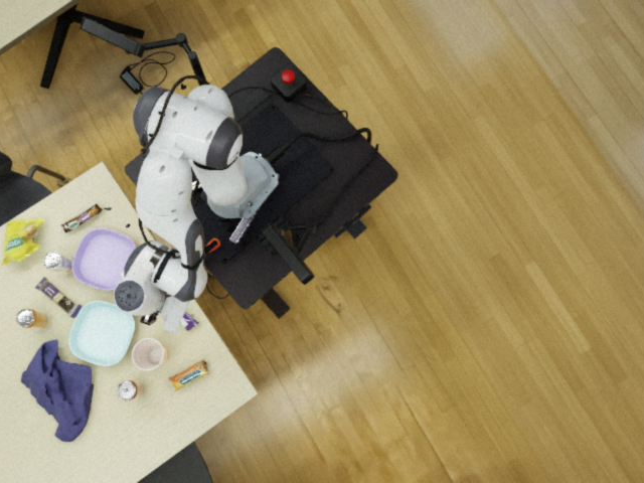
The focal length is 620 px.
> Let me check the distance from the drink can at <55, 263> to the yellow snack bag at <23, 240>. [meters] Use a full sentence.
The direct distance between the drink can at <55, 263> and the yellow snack bag at <23, 240> works out to 0.14 m.
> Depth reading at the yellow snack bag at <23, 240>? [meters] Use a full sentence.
The image puts the yellow snack bag at <23, 240> at a depth of 1.88 m.
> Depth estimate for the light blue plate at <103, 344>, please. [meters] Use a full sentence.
From the lens, the light blue plate at <103, 344> is about 1.89 m away.
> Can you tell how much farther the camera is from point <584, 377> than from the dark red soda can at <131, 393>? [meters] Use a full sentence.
Measured from the camera, point <584, 377> sits behind the dark red soda can at <131, 393> by 0.83 m.
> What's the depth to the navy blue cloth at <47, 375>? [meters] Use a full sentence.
The image puts the navy blue cloth at <47, 375> at a depth of 1.81 m.
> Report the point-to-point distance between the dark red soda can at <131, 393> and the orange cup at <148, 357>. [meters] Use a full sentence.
A string stretched from the dark red soda can at <131, 393> to the orange cup at <148, 357> would measure 0.14 m.
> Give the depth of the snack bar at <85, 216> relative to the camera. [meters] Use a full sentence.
Along the camera's viewing axis, the snack bar at <85, 216> is 1.94 m out.
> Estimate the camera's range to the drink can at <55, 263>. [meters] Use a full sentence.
In this image, the depth of the drink can at <55, 263> is roughly 1.84 m.
